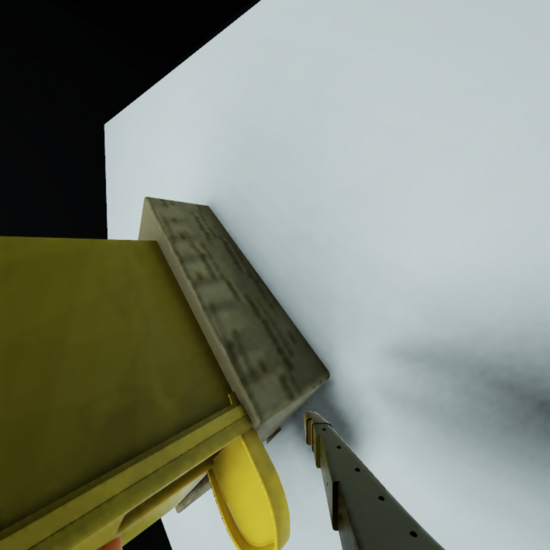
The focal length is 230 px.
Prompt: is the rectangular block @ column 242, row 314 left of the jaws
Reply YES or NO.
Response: YES

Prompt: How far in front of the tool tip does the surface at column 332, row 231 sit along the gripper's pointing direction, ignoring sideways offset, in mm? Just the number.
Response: 69

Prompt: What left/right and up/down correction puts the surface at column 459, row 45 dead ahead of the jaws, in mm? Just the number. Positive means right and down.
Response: +88, -177

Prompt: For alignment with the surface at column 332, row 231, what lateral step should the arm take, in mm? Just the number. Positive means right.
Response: +41

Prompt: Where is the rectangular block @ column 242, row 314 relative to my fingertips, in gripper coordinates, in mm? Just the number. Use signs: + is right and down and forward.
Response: -26, -30, +74

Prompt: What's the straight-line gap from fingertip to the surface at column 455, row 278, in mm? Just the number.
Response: 114

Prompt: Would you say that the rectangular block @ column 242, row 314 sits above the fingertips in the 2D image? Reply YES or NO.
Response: YES

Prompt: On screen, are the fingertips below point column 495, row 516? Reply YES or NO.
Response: NO

